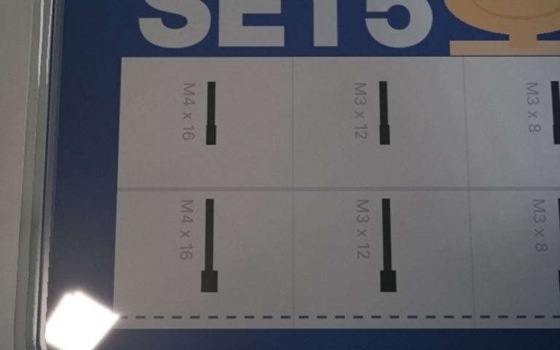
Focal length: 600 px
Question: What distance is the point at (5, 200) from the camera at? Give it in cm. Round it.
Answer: 10 cm

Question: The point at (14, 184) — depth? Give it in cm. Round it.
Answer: 10 cm

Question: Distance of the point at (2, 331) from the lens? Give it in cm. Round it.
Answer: 9 cm

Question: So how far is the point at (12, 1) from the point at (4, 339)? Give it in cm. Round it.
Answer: 5 cm

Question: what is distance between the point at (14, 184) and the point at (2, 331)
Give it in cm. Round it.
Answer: 2 cm

